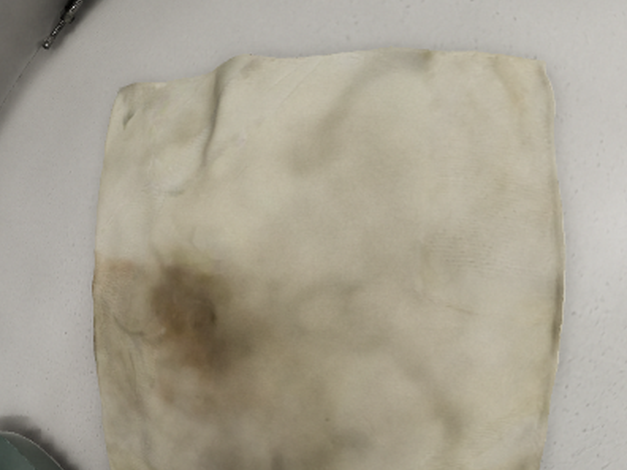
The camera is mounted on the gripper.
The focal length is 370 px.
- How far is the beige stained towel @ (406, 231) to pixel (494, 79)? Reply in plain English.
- My estimate is 3.9 inches.
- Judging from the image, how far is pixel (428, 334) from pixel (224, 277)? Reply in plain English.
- Straight line: 4.4 inches.
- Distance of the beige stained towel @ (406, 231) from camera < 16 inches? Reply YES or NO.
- YES
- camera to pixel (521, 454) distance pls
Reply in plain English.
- Roughly 5.7 inches.
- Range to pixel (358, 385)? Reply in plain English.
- Roughly 6.8 inches.
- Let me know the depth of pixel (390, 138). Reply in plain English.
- The depth is 7.0 inches.
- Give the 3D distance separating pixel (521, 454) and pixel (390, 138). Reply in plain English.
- 7.1 inches
